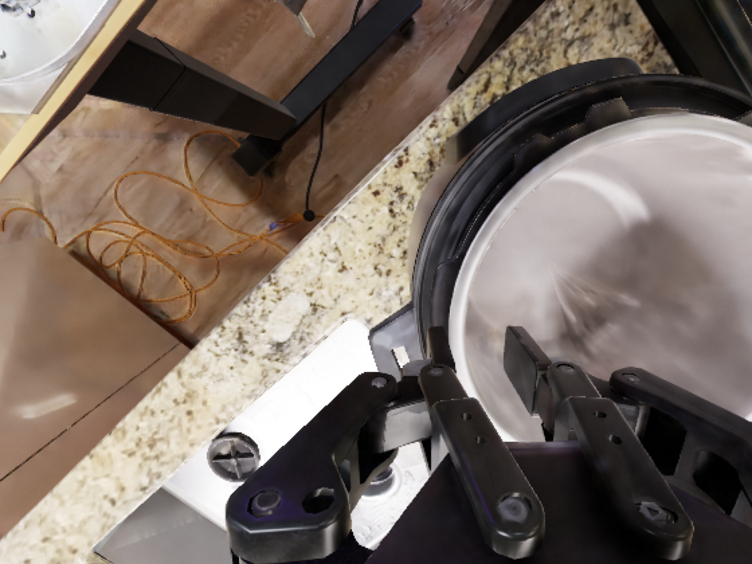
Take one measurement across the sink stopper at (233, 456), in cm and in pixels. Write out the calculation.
True span ≈ 8.6 cm
Opposite edges: (216, 474), (252, 438)
Apparent span = √((252 - 216)² + (474 - 438)²) = 51 px
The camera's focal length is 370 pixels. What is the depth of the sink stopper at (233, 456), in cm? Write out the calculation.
Distance from the camera = focal length × true span / apparent span = 370 × 8.6 / 51 = 62.4 cm
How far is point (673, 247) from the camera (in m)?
0.290
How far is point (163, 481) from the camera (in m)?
0.467
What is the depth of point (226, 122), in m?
0.709
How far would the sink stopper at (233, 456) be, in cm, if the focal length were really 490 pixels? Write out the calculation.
Distance from the camera = focal length × true span / apparent span = 490 × 8.6 / 51 = 82.6 cm
